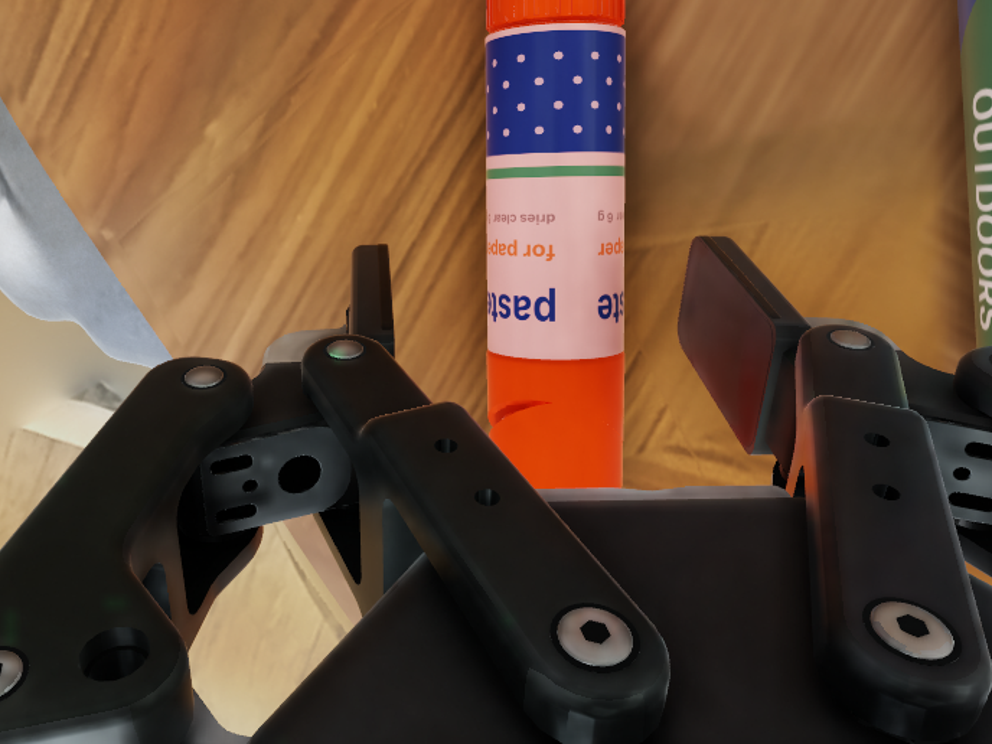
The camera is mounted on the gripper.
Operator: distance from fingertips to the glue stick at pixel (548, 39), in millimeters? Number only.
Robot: 46
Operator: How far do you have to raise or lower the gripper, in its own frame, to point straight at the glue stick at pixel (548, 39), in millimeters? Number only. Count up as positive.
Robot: 43
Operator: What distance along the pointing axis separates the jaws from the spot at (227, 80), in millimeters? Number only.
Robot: 43
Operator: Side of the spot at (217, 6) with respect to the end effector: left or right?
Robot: left
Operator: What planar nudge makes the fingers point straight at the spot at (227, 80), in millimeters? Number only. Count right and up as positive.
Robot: -64, 30
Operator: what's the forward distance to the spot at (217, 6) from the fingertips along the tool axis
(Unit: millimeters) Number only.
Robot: 48
